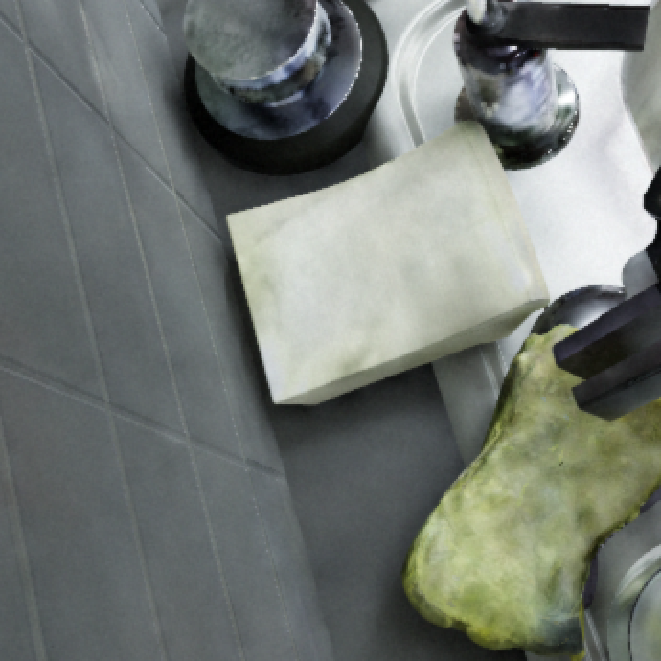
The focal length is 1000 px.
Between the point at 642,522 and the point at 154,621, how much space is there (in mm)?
181

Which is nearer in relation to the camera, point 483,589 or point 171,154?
point 483,589

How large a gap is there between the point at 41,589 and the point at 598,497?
0.19 meters

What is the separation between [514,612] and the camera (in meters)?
0.30

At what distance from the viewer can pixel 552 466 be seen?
31.6cm

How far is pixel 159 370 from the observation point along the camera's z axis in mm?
268

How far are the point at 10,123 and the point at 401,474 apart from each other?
182 millimetres

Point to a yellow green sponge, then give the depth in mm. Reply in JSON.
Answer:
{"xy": [533, 460], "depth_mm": 317}

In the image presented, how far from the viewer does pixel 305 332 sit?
0.34m

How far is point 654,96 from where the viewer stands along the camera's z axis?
0.46 m

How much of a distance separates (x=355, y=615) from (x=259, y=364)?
97 mm

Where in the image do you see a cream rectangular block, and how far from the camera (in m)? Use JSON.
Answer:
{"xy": [405, 230], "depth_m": 0.340}

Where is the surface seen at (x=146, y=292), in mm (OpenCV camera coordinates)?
(-50, -10, 280)

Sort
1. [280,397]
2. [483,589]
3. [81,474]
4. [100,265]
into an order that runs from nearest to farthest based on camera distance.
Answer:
[81,474]
[100,265]
[483,589]
[280,397]

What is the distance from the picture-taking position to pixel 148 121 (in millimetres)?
346

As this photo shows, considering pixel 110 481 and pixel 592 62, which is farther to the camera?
pixel 592 62

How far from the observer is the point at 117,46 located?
34.2cm

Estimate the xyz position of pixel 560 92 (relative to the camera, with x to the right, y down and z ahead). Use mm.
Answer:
(86, -89, 367)

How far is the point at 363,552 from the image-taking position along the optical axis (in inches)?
13.66
